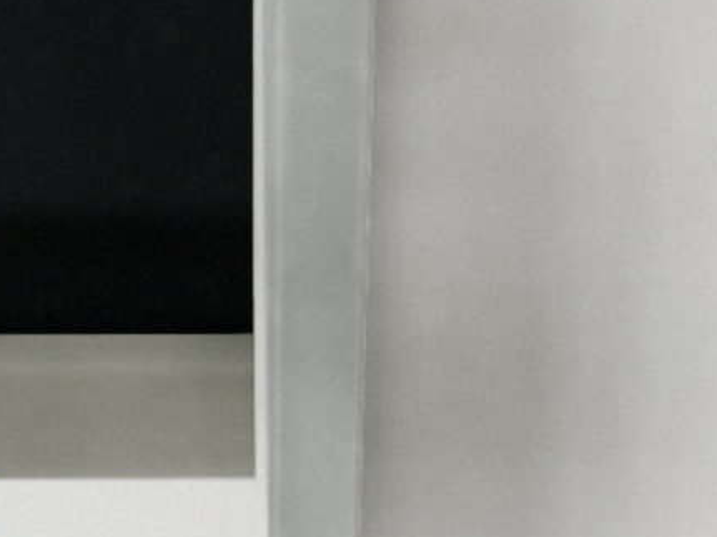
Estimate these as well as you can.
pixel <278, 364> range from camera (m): 0.084
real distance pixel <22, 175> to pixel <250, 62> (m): 0.027
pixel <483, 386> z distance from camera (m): 0.113
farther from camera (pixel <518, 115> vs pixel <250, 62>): pixel <250, 62>
